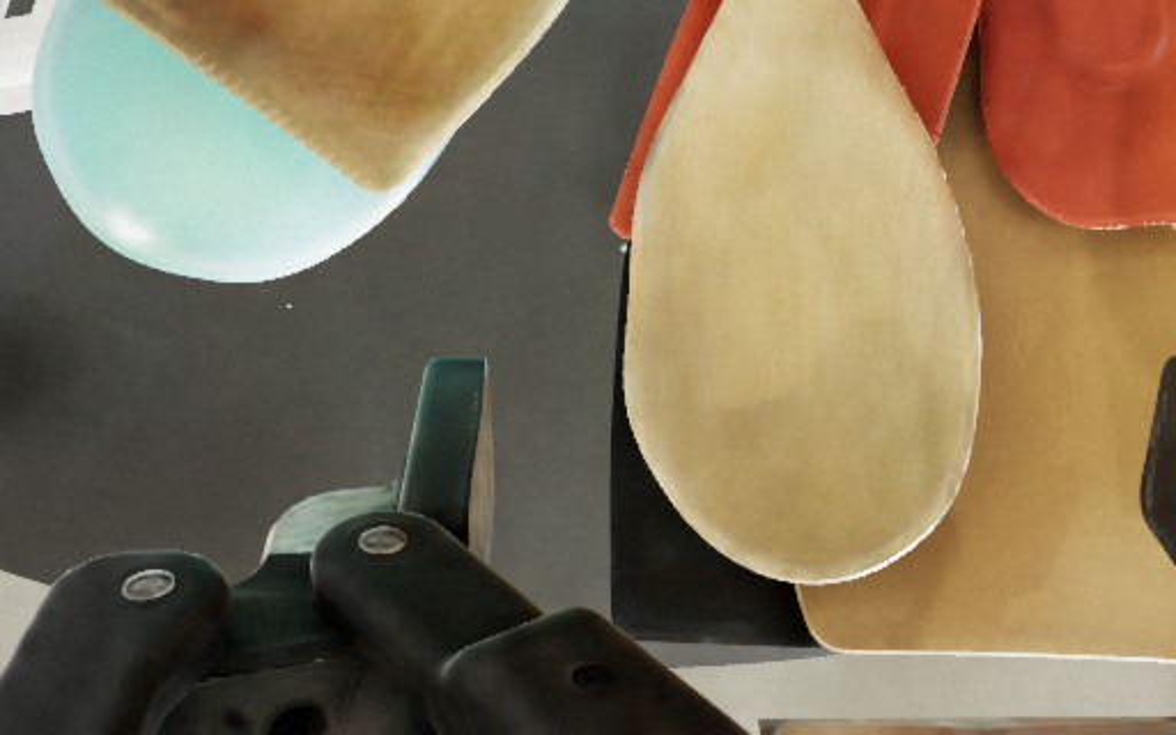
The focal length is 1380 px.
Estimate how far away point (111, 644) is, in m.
0.102
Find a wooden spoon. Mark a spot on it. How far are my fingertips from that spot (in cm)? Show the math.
Where the fingertips would meet: pixel (809, 396), depth ≈ 17.1 cm
Wooden spoon: pixel (848, 299), depth ≈ 23.2 cm
Forward = object depth − fingertip depth = 23.2 − 17.1 = 6.1 cm
Right of the fingertips ≈ 1.6 cm
Down from the fingertips ≈ -1.5 cm
Total distance = √(forward² + right² + down²) = √(6.1² + 1.6² + (-1.5)²) = 6.5 cm
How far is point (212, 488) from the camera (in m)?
0.742
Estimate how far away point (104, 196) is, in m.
0.203
